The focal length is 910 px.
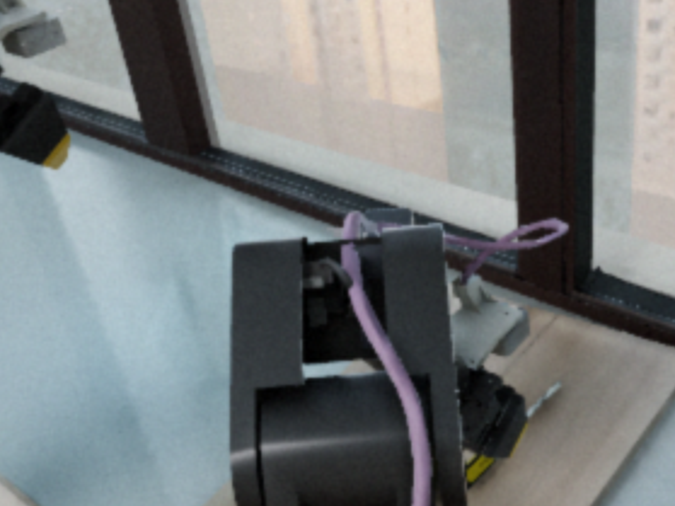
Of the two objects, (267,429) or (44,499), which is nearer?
(267,429)

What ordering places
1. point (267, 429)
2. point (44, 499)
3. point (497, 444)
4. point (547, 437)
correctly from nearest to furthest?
1. point (267, 429)
2. point (497, 444)
3. point (547, 437)
4. point (44, 499)

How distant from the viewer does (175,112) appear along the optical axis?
150.9 centimetres

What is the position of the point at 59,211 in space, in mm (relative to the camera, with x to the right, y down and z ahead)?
(-431, -62, 1503)

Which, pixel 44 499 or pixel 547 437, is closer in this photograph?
pixel 547 437

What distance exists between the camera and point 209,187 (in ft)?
4.936

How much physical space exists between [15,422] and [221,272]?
336 millimetres

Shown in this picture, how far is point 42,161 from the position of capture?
2.611 feet

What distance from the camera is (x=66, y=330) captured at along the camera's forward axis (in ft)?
3.902

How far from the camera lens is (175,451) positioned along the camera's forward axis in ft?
3.117

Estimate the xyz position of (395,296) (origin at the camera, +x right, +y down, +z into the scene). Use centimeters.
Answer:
(2.4, 1.8, 37.3)

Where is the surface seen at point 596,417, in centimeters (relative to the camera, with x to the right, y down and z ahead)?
(25.5, 16.2, 86.2)

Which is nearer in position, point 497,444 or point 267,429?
point 267,429

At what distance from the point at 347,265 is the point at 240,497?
107 millimetres

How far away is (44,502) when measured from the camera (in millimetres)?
916

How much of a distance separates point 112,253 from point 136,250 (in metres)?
0.035

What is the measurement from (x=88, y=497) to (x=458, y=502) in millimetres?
646

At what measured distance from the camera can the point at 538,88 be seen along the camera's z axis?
950 millimetres

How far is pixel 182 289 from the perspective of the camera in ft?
4.053

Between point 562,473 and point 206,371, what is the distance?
444 mm

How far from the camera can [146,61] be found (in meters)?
1.505

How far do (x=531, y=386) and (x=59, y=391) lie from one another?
0.539 meters

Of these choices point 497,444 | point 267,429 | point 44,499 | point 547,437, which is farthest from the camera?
point 44,499
